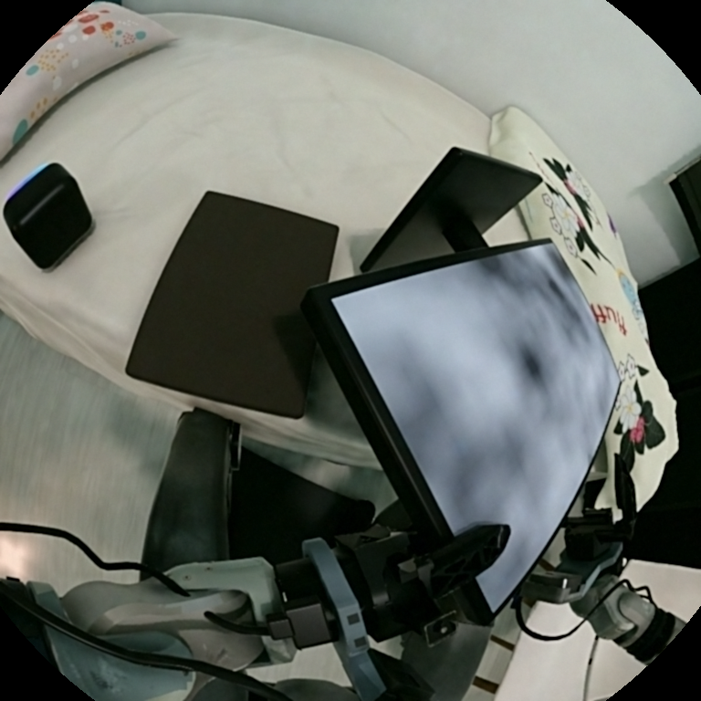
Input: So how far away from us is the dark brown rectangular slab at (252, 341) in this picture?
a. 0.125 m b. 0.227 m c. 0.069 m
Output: b
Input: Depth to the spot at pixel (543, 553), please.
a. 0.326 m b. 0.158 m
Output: b
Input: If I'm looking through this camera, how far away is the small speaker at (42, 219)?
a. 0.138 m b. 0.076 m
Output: a
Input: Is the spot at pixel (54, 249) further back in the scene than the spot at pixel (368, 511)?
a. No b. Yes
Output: a
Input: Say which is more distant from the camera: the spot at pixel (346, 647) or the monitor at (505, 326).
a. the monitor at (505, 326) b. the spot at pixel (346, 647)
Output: a
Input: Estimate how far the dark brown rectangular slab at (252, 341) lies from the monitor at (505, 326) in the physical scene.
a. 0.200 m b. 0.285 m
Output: a
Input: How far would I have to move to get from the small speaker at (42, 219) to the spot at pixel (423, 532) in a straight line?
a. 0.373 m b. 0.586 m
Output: a
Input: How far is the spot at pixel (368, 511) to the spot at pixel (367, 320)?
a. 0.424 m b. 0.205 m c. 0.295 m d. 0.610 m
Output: d
